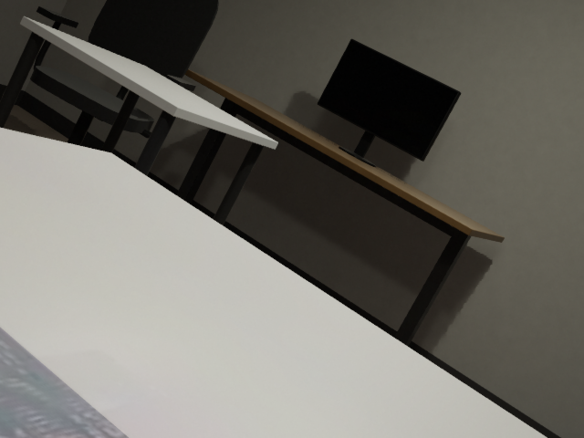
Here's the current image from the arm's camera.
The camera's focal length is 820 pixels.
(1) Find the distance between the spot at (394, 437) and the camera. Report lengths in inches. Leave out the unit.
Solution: 23.1
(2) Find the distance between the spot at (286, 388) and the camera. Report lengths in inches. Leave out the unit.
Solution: 22.4
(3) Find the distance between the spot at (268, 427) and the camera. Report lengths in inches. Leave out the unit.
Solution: 19.4
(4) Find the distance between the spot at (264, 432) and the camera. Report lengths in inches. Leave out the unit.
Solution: 19.0
